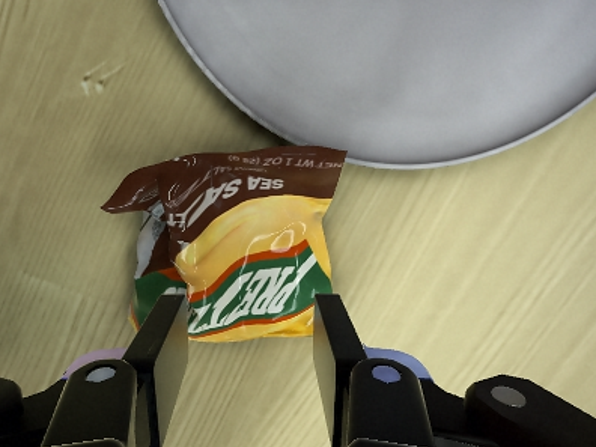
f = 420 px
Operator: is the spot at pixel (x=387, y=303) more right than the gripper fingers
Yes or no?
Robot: Yes
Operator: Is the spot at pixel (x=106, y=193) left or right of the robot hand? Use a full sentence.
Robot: In the photo, the spot at pixel (x=106, y=193) is found to the left of the gripper.
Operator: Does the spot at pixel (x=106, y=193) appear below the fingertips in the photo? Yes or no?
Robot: No.
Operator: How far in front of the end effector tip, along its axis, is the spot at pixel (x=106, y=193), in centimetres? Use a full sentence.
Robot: Projected onto the approach axis, the distance from the fingertips to the spot at pixel (x=106, y=193) comes to 11.6 centimetres.
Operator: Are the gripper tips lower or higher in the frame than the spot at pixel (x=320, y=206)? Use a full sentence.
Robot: In the frame, the gripper tips appear lower than the spot at pixel (x=320, y=206).
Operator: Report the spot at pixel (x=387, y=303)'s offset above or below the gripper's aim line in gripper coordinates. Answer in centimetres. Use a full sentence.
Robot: The gripper's vertical error to the spot at pixel (x=387, y=303), expressed in its own frame, is 4.4 centimetres down.
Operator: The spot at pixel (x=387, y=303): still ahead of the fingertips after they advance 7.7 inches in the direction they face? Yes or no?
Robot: No
